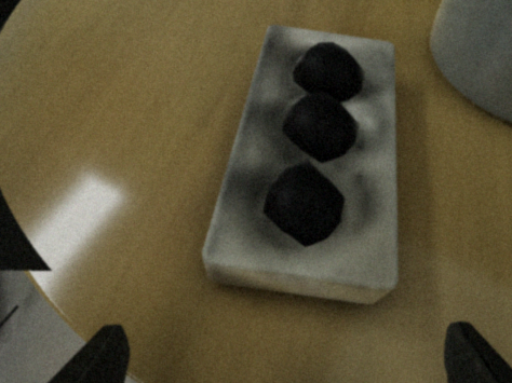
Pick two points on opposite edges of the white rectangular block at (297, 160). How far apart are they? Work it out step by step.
Real size ≈ 7.9 cm
Opposite edges: (231, 151), (396, 175)
Apparent size = √((396 − 231)² + (175 − 151)²) = 167 px
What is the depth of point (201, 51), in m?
0.275
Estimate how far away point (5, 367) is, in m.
0.766
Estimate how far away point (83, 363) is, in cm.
9.0
